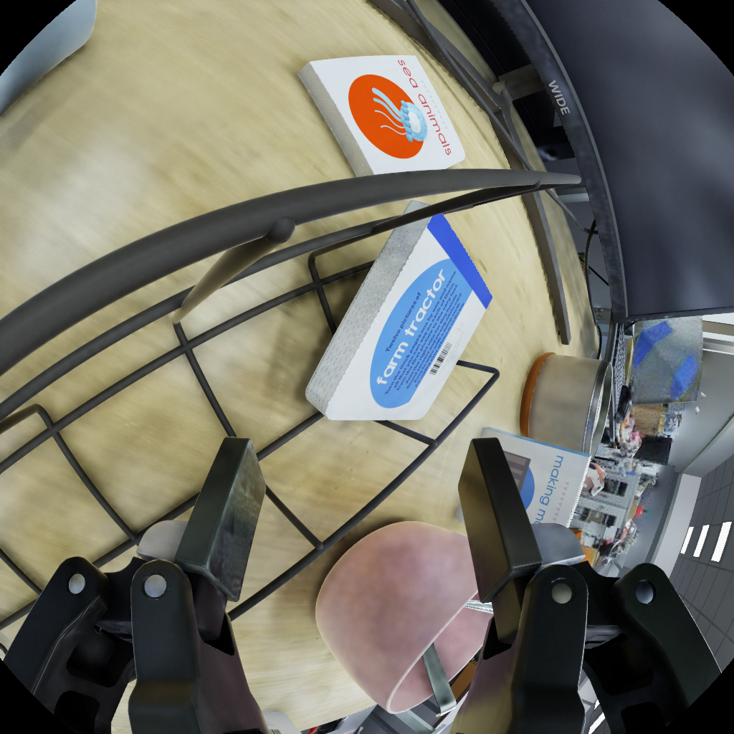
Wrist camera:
Which object has the greater depth, the black holder at (270, 222) or the surface at (602, 174)?
a) the black holder at (270, 222)
b) the surface at (602, 174)
Answer:
b
Estimate depth: the dark utensil at (439, 679).
a) 93mm
b) 59mm
c) 147mm
Answer:
c
How far is the surface at (168, 317) from me, looking through this camera?
a) 109mm
b) 438mm
c) 218mm
Answer:
a
